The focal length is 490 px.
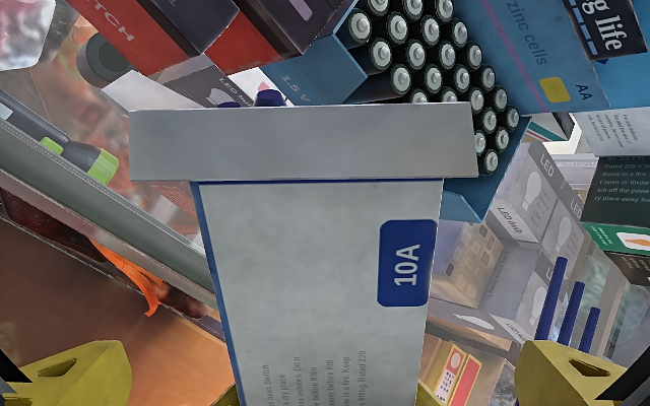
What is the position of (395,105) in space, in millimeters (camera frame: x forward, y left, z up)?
(75, -11, 15)

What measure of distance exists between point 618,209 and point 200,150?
0.40m

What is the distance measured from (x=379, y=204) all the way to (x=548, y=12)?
0.14m

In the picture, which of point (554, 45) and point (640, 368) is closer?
point (640, 368)

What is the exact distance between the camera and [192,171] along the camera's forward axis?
0.08 meters

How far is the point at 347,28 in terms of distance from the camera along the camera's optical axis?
18.0 cm

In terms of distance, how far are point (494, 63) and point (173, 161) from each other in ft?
0.65

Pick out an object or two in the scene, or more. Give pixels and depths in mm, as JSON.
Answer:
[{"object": "narrow white open box", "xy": [289, 186], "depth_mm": 112}]

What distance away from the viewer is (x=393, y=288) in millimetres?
130

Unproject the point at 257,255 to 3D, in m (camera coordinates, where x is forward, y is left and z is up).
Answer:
(0.125, 0.017, -0.013)

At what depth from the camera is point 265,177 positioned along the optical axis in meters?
0.08

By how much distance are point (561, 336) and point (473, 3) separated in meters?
0.29

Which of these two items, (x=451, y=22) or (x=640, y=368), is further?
(x=451, y=22)

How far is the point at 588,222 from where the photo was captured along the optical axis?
1.323ft

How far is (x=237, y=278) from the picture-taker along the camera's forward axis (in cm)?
12.9

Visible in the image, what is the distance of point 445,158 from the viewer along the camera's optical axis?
77mm

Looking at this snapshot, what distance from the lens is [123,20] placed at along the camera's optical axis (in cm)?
15.7

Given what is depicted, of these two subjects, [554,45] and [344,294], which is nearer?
[344,294]
